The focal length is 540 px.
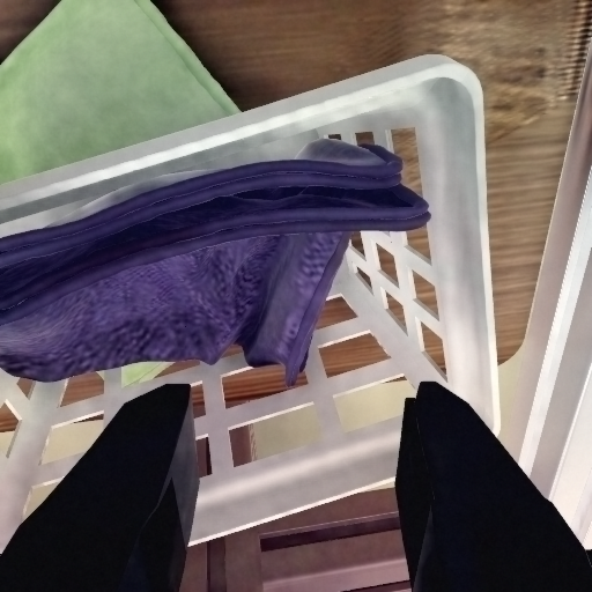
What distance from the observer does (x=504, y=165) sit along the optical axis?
180 millimetres

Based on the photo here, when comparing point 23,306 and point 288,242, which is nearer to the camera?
point 23,306

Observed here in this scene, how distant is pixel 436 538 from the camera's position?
0.227ft

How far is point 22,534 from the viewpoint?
70 millimetres

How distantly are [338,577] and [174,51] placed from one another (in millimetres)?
215

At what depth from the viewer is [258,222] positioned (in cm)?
8.8

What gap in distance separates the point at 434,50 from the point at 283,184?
94 millimetres

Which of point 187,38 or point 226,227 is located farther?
point 187,38

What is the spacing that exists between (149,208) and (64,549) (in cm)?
4.9

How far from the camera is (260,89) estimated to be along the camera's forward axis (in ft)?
0.512

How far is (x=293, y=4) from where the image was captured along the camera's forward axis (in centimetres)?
14.5

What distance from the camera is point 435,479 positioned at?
3.07 inches

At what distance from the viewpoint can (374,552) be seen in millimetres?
242

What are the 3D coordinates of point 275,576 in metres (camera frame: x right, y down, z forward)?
(-0.009, 0.121, 0.235)

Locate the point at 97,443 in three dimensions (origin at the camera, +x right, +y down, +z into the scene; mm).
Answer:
(-31, 23, 86)

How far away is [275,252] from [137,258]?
0.079 meters

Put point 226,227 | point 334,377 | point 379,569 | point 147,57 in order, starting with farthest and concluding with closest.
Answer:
point 379,569 > point 334,377 > point 147,57 > point 226,227
